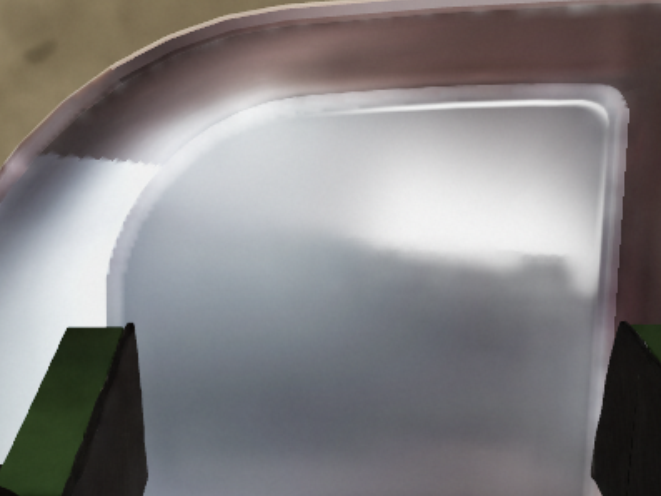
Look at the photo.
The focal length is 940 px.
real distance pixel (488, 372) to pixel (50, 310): 2.8 inches
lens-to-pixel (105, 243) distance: 5.8 inches
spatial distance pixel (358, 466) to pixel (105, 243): 2.2 inches
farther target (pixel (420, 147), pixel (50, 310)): pixel (420, 147)
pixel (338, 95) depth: 5.9 inches
